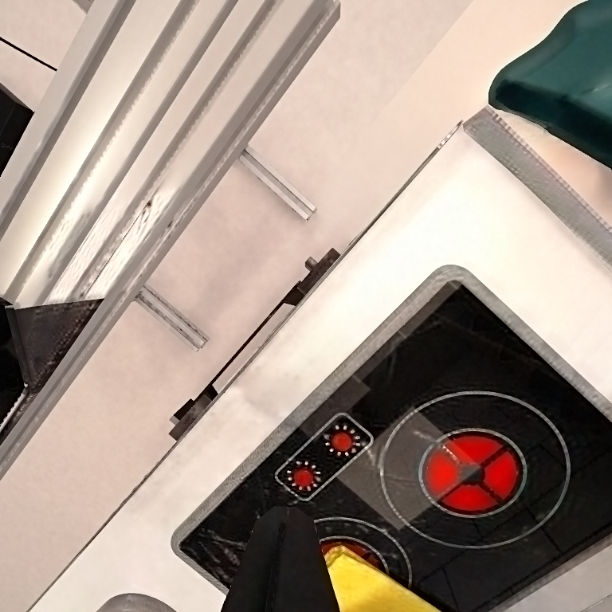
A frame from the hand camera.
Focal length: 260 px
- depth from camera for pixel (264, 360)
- 6.3 inches.
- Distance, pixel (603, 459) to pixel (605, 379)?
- 1.8 inches.
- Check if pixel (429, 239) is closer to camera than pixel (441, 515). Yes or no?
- Yes.
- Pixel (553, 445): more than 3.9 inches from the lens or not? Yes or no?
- Yes.
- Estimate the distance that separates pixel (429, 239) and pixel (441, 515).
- 6.7 inches.
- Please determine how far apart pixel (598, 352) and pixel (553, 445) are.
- 2.3 inches.
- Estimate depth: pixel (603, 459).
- 5.8 inches.
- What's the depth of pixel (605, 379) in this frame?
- 5.6 inches.
